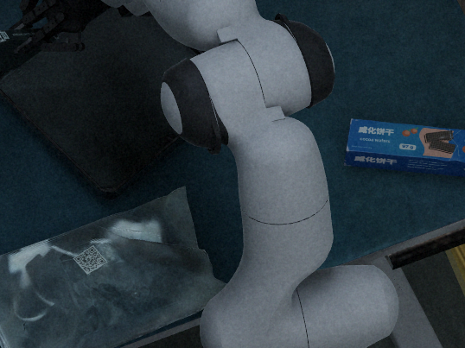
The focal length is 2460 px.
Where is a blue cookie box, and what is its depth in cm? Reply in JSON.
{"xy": [417, 157], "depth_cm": 359.7}
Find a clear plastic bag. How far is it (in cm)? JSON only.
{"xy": [77, 275], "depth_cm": 348.7}
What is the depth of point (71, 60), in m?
3.73
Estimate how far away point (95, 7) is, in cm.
345.3
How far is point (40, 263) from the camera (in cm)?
351.9
